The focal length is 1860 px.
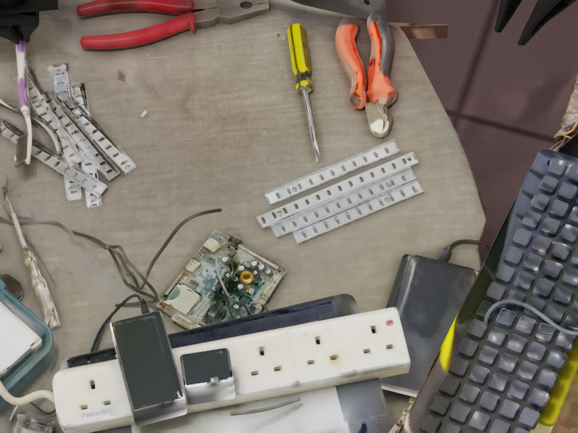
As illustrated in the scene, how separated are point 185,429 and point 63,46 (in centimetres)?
53.5

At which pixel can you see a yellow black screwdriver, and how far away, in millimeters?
[294, 31], 2078 millimeters

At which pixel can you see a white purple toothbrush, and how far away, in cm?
[19, 158], 197.1 cm

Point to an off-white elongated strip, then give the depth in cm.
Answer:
[39,281], 194.5 cm

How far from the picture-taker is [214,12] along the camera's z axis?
2100mm

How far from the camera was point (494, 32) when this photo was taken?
3.226 metres

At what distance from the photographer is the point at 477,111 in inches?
123.94

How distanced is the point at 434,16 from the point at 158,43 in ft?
4.015

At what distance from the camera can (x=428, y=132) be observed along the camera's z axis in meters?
2.031

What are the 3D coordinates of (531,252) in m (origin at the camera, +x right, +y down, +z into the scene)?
(0.221, 0.033, 1.690)

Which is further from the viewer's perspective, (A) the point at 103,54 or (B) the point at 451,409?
(A) the point at 103,54

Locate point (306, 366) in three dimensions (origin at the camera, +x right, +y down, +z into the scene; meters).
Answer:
(0.017, 0.144, 1.781)

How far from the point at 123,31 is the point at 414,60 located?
33.0 centimetres

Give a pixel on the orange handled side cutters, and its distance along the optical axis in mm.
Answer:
[381,45], 2065 mm

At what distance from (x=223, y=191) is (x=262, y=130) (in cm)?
8.8

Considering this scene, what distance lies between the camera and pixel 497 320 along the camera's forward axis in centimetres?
165.7

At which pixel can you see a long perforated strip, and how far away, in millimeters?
[43, 100], 2062 millimeters

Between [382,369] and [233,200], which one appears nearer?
[382,369]

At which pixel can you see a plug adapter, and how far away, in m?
(218, 383), 1.730 m

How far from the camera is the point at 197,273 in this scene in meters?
1.950

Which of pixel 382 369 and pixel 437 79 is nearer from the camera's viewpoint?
pixel 382 369

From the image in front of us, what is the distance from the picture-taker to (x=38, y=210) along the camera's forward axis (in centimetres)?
199.9

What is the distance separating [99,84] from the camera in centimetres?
207.5
